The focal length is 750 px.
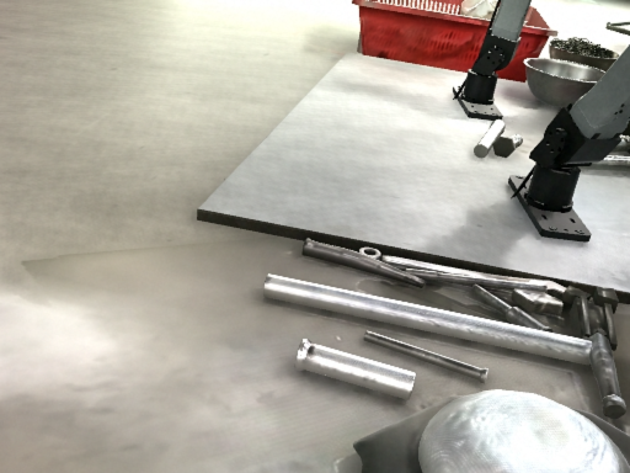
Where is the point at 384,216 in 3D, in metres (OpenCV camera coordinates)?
(0.094, -0.027, 1.003)

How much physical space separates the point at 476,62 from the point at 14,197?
3.218 ft

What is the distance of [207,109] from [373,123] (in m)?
0.305

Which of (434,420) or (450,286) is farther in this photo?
(450,286)

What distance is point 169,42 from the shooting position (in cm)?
178.1

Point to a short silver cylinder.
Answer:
[334,363]

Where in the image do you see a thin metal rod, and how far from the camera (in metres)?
(476,372), 0.716 metres

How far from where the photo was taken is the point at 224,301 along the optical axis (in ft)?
2.594

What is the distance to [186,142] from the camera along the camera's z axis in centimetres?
119.8

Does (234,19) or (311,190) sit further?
(234,19)

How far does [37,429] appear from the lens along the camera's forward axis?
0.587 metres

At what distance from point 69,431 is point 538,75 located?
1.328 m

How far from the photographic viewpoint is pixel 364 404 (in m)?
0.668

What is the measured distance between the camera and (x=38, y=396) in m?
0.622

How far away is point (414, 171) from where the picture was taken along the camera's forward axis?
117.0cm

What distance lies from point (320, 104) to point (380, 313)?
0.737 meters

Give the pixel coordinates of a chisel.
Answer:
[379,269]

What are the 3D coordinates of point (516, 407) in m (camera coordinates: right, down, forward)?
(0.160, 0.136, 0.593)

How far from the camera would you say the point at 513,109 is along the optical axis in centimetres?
159.1

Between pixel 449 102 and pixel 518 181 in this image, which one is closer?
pixel 518 181
